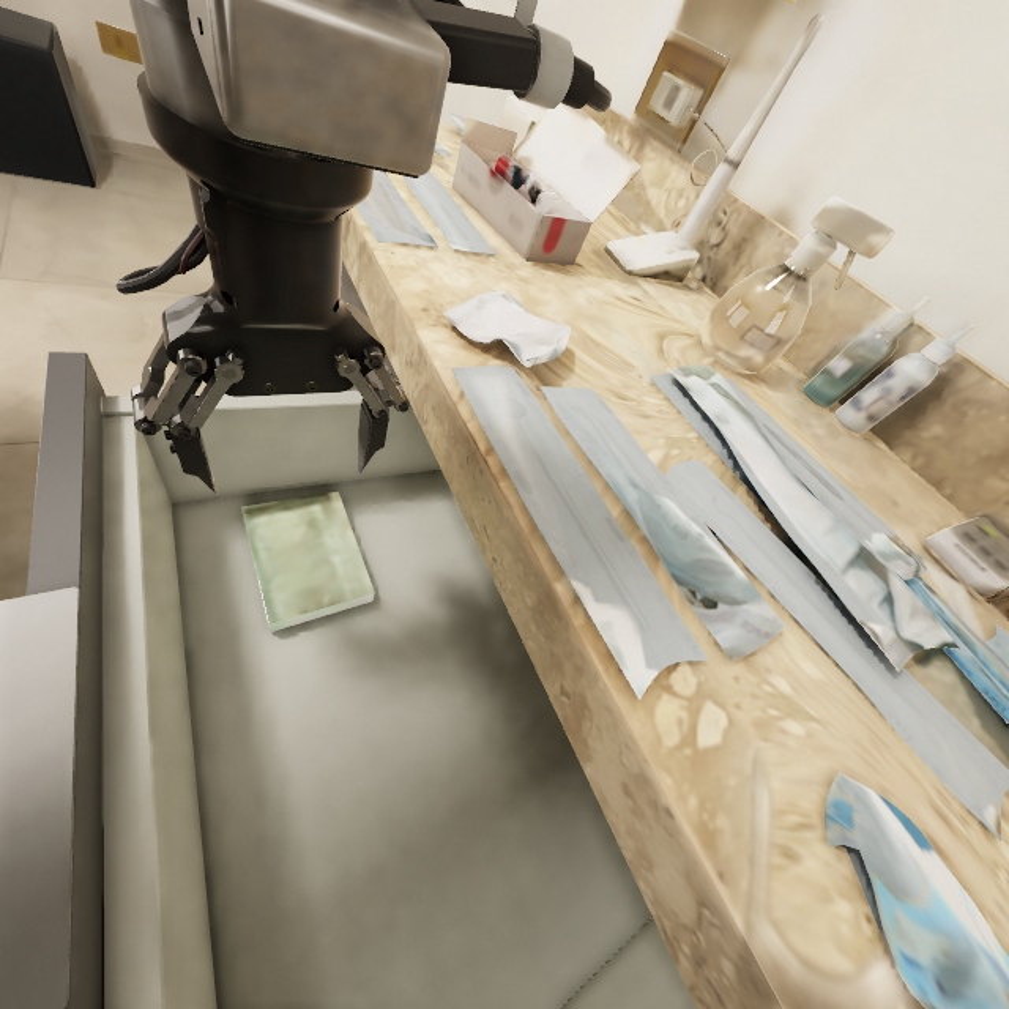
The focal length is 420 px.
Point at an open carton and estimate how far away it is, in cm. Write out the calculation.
Location: (587, 171)
Edges: (487, 223), (592, 118)
Apparent span = √((592 − 487)² + (223 − 118)²) = 148 px
Real span ≈ 16.5 cm
Depth = focal length × real span ÷ apparent span = 420 × 16.5 ÷ 148 = 46.8 cm
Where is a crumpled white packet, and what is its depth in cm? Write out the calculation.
Location: (536, 342)
Edges: (462, 302), (562, 352)
Apparent span = √((562 − 462)² + (352 − 302)²) = 112 px
Real span ≈ 9.0 cm
Depth = focal length × real span ÷ apparent span = 420 × 9.0 ÷ 112 = 33.8 cm
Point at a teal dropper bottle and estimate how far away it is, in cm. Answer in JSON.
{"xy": [886, 338], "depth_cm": 43.2}
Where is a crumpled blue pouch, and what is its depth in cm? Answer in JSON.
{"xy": [973, 967], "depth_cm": 16.1}
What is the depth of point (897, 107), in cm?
45.8
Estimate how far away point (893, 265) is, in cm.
48.1
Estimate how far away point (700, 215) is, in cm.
54.6
